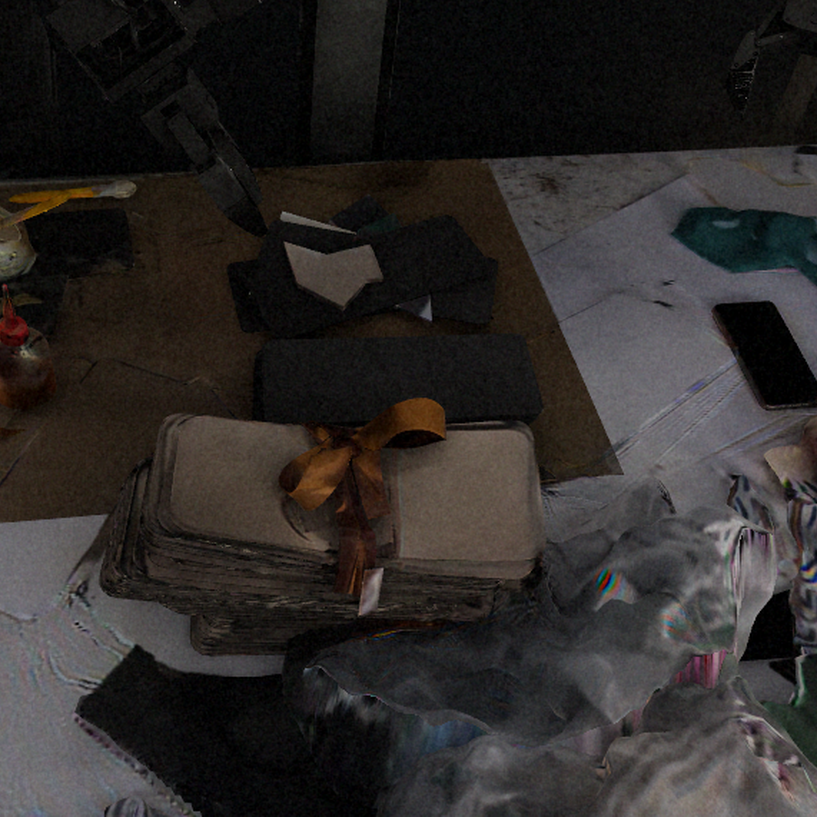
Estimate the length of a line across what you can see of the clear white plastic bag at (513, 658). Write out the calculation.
True size ≈ 42.2 cm
Edges: (319, 768), (754, 523)
Size in the image = √((754 − 319)² + (768 − 523)²) = 499 px
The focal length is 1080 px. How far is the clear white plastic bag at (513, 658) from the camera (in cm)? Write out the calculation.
Distance from the camera = focal length × true size / size in the image = 1080 × 42.2 / 499 = 91.3 cm
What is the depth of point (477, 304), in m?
1.277
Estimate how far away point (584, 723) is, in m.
0.826
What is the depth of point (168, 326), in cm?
122.3
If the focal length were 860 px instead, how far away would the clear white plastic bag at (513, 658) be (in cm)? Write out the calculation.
Distance from the camera = focal length × true size / size in the image = 860 × 42.2 / 499 = 72.7 cm
